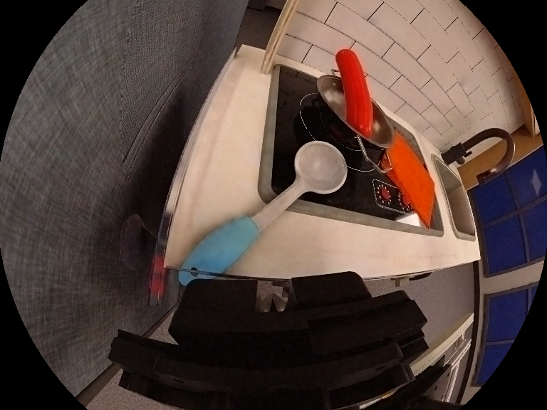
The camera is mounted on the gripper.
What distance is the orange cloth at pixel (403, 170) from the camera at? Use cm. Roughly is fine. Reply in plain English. Measured from the camera, the orange cloth at pixel (403, 170) is 19 centimetres away.
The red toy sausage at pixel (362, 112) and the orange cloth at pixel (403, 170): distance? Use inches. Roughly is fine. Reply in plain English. The estimated distance from the orange cloth at pixel (403, 170) to the red toy sausage at pixel (362, 112) is 4 inches.
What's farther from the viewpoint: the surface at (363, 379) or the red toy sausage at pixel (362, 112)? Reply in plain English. When the surface at (363, 379) and the red toy sausage at pixel (362, 112) are compared by camera distance, the farther is the red toy sausage at pixel (362, 112).
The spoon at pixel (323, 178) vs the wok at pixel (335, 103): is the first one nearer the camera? Yes
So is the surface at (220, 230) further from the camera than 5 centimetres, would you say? Yes
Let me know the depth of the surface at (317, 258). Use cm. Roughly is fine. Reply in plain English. The surface at (317, 258) sits 12 centimetres from the camera.
